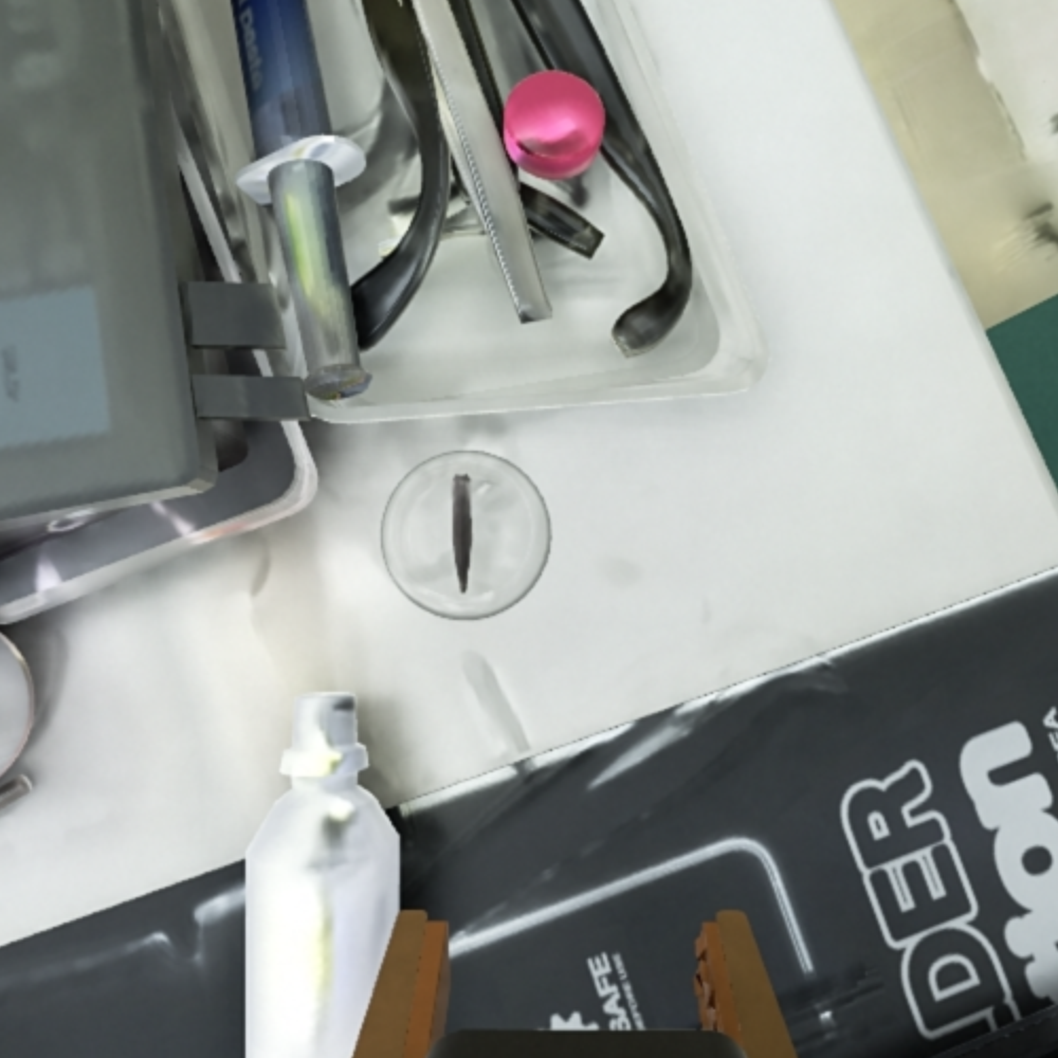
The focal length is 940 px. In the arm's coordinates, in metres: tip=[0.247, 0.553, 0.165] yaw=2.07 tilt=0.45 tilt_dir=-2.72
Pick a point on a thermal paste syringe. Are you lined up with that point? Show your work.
Thermal paste syringe: at (286, 53)
Spot straight below the gripper: (555, 839)
Offset right in the picture ≈ -0.058 m
Offset up in the picture ≈ 0.169 m
Picture right, in the arm's axes = (cos(yaw), sin(yaw)) = (cos(2.07), sin(2.07)) = (-0.479, 0.878)
Picture up, in the arm's axes = (-sin(yaw), cos(yaw)) = (-0.878, -0.479)
Move = offset right · picture right + offset up · picture up = -0.058 · (-0.479, 0.878) + 0.169 · (-0.878, -0.479) = (-0.121, -0.132) m
Goal = tip + move = (0.247, 0.553) + (-0.121, -0.132) = (0.126, 0.421) m
Length of the move = √((-0.121)² + (-0.132)²) = 0.179 m
Lined up (within 0.02 m)? 0.179 ≥ 0.02, so no
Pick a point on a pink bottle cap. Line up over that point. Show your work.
Pink bottle cap: at (540, 128)
Spot straight below the gripper: (555, 839)
Offset right in the picture ≈ -0.004 m
Offset up in the picture ≈ 0.154 m
Picture right, in the arm's axes = (cos(yaw), sin(yaw)) = (cos(2.07), sin(2.07)) = (-0.479, 0.878)
Picture up, in the arm's axes = (-sin(yaw), cos(yaw)) = (-0.878, -0.479)
Move = offset right · picture right + offset up · picture up = -0.004 · (-0.479, 0.878) + 0.154 · (-0.878, -0.479) = (-0.133, -0.077) m
Goal = tip + move = (0.247, 0.553) + (-0.133, -0.077) = (0.114, 0.476) m
Length of the move = √((-0.133)² + (-0.077)²) = 0.154 m
Lined up before moving (within 0.02 m)? 0.154 ≥ 0.02, so no
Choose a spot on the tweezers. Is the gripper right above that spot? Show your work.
Tweezers: at (453, 89)
Spot straight below the gripper: (555, 839)
Offset right in the picture ≈ -0.022 m
Offset up in the picture ≈ 0.162 m
Picture right, in the arm's axes = (cos(yaw), sin(yaw)) = (cos(2.07), sin(2.07)) = (-0.479, 0.878)
Picture up, in the arm's axes = (-sin(yaw), cos(yaw)) = (-0.878, -0.479)
Move = offset right · picture right + offset up · picture up = -0.022 · (-0.479, 0.878) + 0.162 · (-0.878, -0.479) = (-0.132, -0.097) m
Goal = tip + move = (0.247, 0.553) + (-0.132, -0.097) = (0.115, 0.456) m
Length of the move = √((-0.132)² + (-0.097)²) = 0.164 m
Lined up (within 0.02 m)? 0.164 ≥ 0.02, so no
